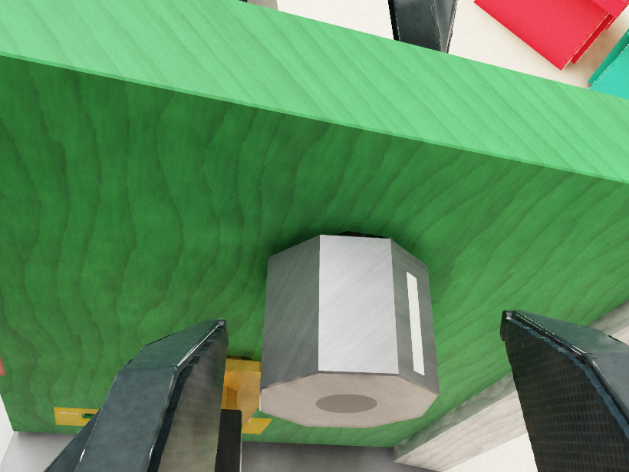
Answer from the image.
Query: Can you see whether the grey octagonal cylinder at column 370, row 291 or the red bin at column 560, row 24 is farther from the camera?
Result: the red bin
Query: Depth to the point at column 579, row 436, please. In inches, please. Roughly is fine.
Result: 3 inches
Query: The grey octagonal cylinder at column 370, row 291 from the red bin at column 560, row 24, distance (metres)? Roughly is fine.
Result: 0.46 metres
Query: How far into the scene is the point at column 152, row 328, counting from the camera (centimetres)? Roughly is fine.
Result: 13 centimetres
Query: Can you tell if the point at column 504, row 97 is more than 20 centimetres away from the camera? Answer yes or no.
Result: no
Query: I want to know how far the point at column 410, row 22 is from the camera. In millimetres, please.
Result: 116 millimetres
